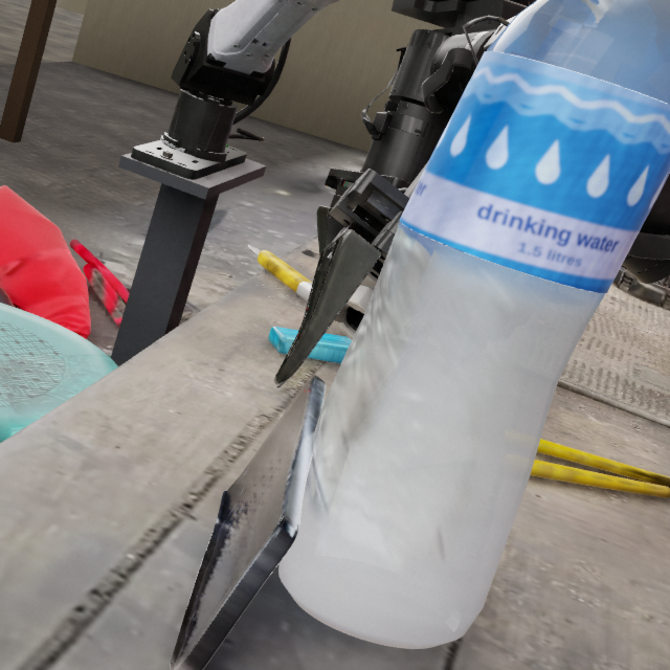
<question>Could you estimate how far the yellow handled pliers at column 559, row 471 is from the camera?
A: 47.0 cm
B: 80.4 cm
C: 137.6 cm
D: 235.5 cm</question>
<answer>B</answer>
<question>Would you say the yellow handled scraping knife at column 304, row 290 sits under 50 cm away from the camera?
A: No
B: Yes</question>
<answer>A</answer>
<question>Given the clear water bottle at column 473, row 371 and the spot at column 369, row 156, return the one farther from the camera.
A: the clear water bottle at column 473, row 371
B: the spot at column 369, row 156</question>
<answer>B</answer>
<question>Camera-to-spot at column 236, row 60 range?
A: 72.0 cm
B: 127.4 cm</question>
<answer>B</answer>
